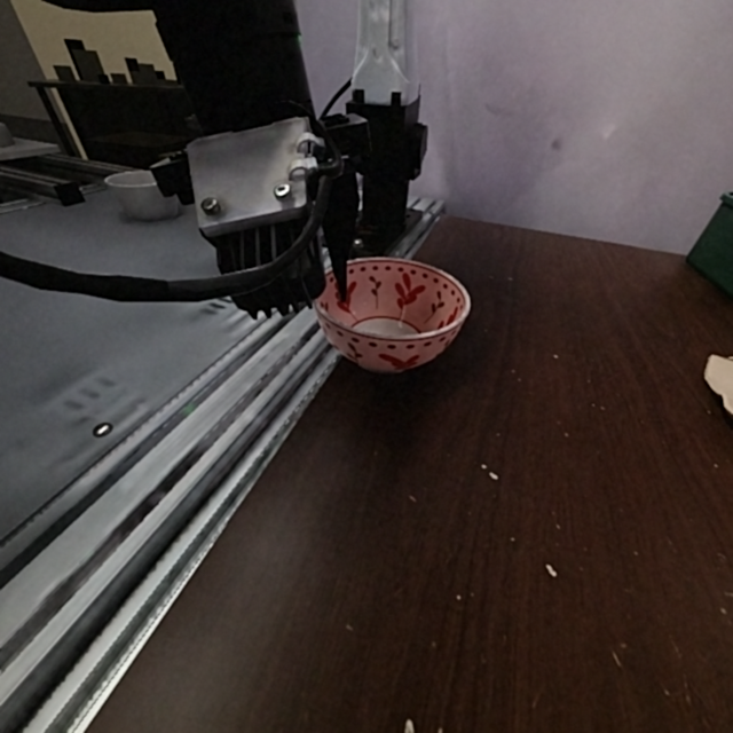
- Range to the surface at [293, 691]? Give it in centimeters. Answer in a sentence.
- The picture puts the surface at [293, 691] at a depth of 12.1 centimeters.
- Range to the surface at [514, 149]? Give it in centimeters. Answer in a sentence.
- The picture puts the surface at [514, 149] at a depth of 52.9 centimeters.
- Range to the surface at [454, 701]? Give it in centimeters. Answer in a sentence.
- The picture puts the surface at [454, 701] at a depth of 12.1 centimeters.
